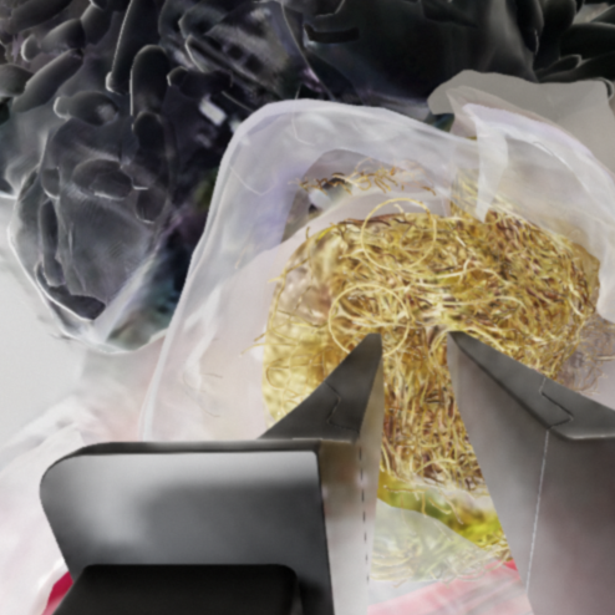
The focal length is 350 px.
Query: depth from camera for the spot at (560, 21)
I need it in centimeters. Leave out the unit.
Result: 16.4
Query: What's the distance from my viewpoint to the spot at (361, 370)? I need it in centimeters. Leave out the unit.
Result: 8.0
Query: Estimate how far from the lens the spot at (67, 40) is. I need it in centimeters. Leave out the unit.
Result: 17.5
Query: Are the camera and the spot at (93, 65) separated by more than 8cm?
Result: yep
